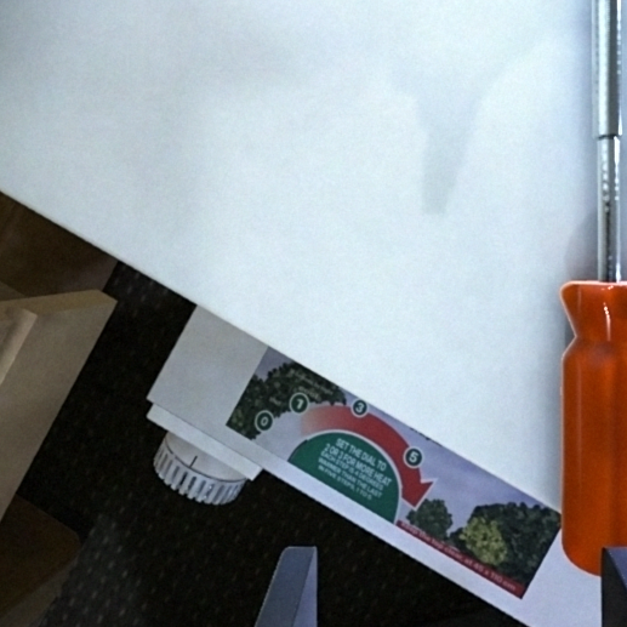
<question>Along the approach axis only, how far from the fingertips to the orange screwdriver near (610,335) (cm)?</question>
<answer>Approximately 5.9 centimeters.</answer>
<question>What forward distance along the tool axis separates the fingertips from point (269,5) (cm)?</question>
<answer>Approximately 9.9 centimeters.</answer>
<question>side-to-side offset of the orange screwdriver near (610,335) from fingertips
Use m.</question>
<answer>0.050 meters right.</answer>
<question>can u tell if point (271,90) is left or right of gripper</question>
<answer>Left.</answer>
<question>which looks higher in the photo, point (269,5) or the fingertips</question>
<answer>Point (269,5).</answer>
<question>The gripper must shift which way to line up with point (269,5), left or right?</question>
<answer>Left.</answer>
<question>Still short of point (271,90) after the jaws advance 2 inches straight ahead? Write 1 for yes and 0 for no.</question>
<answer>1</answer>
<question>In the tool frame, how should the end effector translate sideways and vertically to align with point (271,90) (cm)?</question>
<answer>6.0 centimeters left, then 12.3 centimeters up.</answer>
